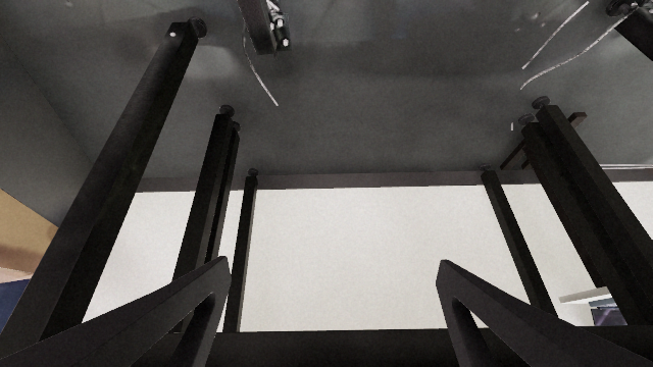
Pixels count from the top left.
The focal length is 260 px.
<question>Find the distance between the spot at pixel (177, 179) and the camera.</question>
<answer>1302 millimeters.</answer>
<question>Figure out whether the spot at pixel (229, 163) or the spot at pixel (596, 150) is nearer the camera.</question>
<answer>The spot at pixel (229, 163).</answer>
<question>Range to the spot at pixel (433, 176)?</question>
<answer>1283 millimeters.</answer>
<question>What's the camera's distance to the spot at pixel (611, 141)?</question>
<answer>1122 millimeters.</answer>
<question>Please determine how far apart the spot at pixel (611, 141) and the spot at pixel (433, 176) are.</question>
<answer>736 millimeters.</answer>
